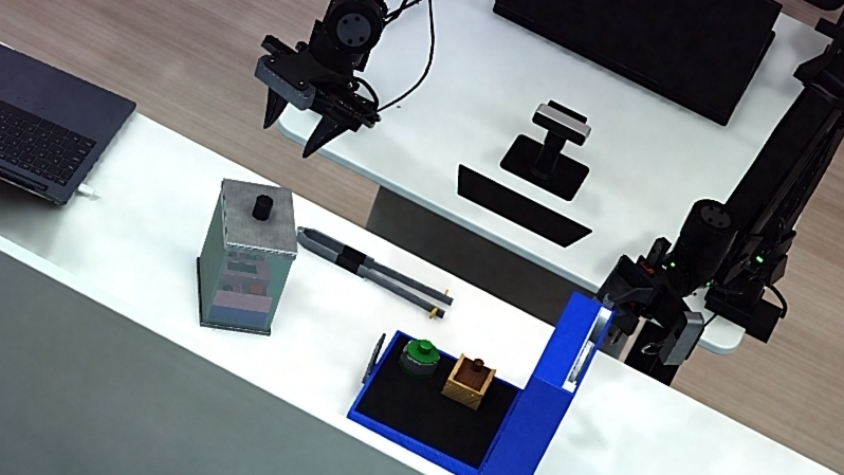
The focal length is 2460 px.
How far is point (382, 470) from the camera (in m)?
2.365
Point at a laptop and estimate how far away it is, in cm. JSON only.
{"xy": [28, 129], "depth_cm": 305.6}
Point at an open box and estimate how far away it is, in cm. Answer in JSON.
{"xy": [474, 398], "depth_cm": 287.7}
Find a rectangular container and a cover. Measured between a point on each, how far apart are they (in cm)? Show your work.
Rectangular container: at (251, 286), depth ≈ 288.2 cm
Cover: at (257, 227), depth ≈ 286.5 cm
Gap across the image ≈ 6.8 cm
Depth gap = 288.2 - 286.5 = 1.7 cm
Total distance = √(gap across the image² + depth gap²) = √(6.8² + 1.7²) = 7.0 cm
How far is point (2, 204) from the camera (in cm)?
296.5
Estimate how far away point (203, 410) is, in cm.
240.9
